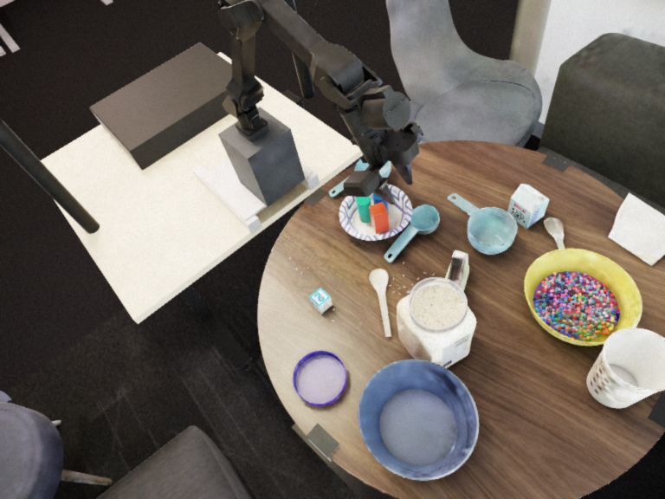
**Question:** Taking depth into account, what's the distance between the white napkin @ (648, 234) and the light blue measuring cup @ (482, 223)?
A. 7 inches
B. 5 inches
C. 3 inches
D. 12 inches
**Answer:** D. 12 inches

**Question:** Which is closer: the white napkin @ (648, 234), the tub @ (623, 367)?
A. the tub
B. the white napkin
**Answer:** A. the tub

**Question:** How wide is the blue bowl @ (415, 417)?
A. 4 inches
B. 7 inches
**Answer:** B. 7 inches

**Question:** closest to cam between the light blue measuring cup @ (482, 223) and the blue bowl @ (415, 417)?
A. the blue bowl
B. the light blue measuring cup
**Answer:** A. the blue bowl

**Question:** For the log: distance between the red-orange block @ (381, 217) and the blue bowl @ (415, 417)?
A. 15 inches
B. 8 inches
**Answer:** A. 15 inches

